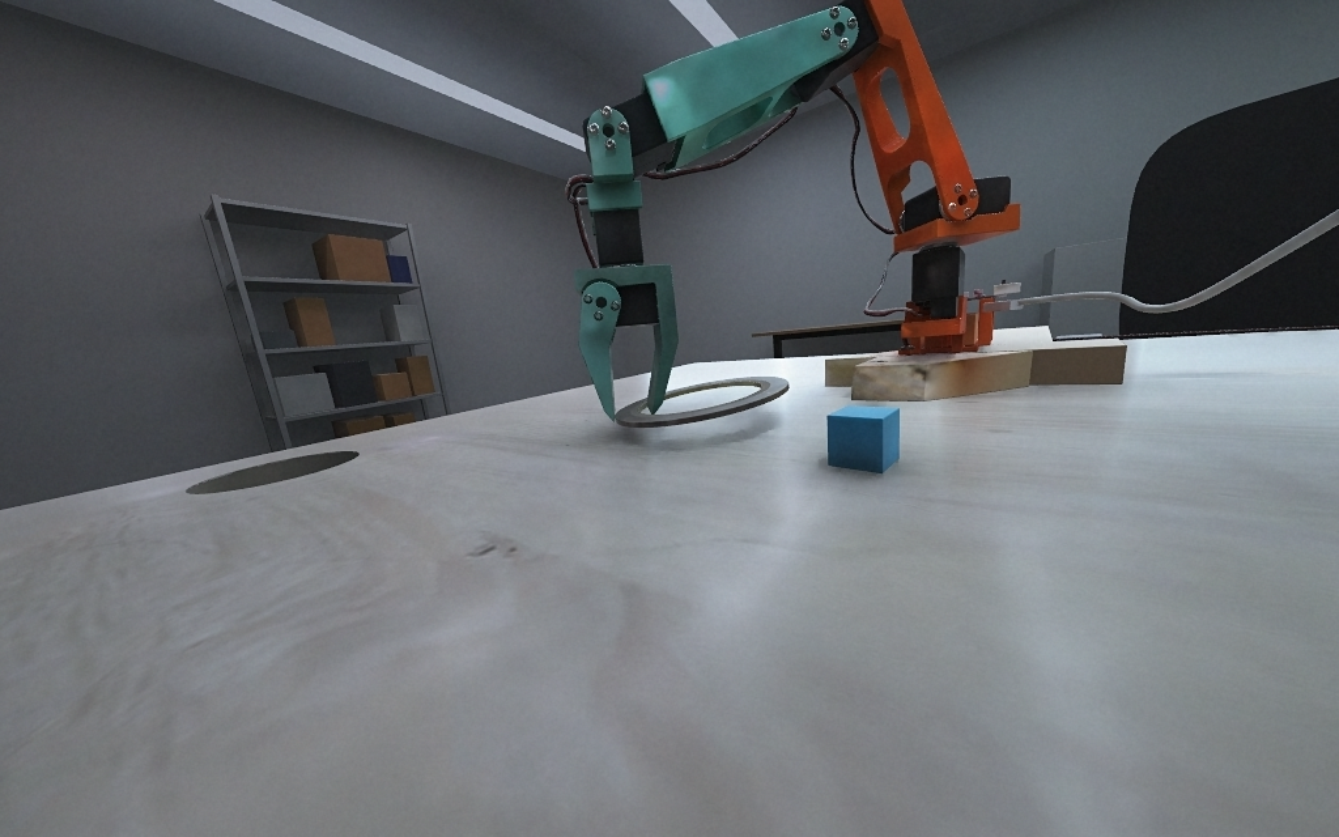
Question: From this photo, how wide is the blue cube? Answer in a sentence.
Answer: In reality, the blue cube is 2.6cm wide.

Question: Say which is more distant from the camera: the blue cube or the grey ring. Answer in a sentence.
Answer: Of the blue cube and the grey ring, the one with the larger depth is the grey ring.

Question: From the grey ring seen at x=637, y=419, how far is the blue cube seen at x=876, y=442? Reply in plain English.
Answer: Straight-line distance, the grey ring seen at x=637, y=419 to the blue cube seen at x=876, y=442: 11.8cm.

